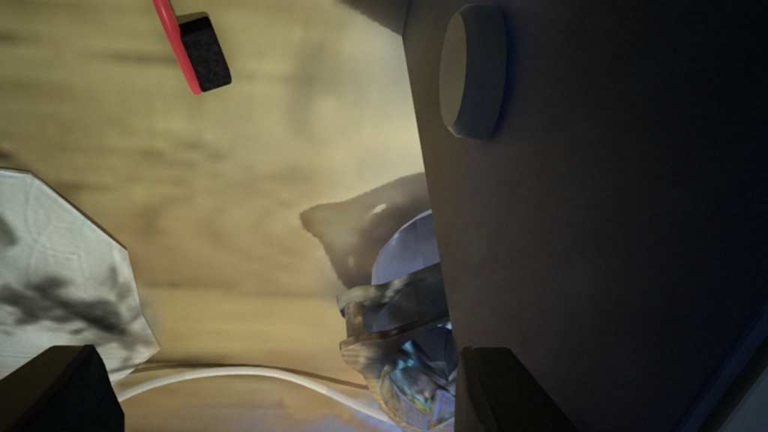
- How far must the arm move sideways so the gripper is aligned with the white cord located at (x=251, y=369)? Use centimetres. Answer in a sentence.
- The lateral offset of the white cord located at (x=251, y=369) from the gripper fingertips is 5.7 centimetres to the left.
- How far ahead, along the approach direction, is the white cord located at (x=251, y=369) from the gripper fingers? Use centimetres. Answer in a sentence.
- The gripper's remaining advance to be level with the white cord located at (x=251, y=369) is 27.5 centimetres.
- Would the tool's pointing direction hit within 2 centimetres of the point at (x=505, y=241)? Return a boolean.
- False
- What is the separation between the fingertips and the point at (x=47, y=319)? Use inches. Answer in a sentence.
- From the end effector fingertips to the point at (x=47, y=319) it is 13.4 inches.
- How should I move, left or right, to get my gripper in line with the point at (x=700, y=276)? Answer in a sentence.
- To line up with the point at (x=700, y=276), the gripper must shift right.
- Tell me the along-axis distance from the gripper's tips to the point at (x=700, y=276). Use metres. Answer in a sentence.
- The point at (x=700, y=276) lies ahead of the gripper tips, along the gripper axis, by 0.021 metres.
